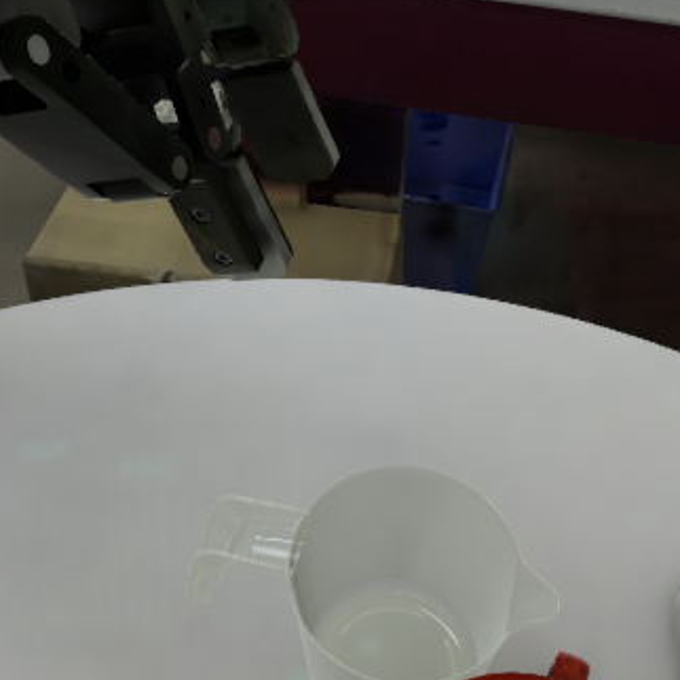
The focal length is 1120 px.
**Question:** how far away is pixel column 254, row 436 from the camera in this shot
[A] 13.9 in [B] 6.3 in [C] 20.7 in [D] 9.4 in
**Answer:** [C]

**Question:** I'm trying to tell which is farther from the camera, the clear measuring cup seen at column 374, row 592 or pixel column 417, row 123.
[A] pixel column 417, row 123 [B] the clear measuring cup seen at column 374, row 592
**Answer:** [A]

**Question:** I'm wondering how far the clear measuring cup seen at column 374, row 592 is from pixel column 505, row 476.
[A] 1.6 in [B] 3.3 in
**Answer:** [B]

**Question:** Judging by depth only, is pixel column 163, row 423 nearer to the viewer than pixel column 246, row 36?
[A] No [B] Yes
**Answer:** [A]

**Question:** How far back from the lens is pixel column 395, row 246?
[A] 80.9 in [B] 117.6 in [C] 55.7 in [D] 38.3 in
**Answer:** [D]

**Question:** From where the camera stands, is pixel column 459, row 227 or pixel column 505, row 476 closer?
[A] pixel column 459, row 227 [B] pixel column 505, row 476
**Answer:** [B]

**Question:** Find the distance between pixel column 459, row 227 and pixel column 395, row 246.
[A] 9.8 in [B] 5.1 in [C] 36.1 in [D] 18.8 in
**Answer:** [D]

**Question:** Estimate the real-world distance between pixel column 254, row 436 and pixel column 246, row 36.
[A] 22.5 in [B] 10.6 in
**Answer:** [B]

